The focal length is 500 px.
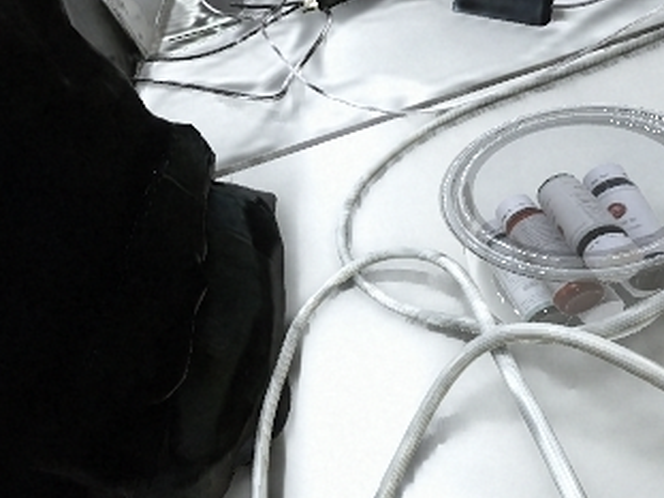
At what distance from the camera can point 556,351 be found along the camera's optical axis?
29.8 cm

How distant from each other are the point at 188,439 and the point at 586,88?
1.311ft

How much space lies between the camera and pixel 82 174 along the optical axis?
258 mm

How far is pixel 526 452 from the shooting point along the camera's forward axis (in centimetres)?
26.6

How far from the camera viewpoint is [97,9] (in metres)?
0.69

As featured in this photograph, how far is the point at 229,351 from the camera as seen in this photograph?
0.30 meters

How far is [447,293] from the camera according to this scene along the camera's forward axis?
0.34m

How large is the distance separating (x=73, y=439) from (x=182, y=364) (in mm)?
64

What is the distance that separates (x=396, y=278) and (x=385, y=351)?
0.194ft

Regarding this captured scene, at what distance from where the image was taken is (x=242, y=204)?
0.41 metres

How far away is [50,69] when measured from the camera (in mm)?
271

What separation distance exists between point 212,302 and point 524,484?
0.20m

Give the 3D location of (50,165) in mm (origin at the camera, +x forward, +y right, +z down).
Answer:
(241, -147, -42)

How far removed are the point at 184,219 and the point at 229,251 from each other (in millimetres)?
48

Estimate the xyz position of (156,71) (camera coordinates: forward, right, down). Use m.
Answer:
(0.751, -0.276, -0.267)

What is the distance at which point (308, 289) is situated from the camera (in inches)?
14.92

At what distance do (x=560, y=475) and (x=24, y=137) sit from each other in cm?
28.9

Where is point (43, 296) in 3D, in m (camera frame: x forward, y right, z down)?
(0.204, -0.130, 0.021)
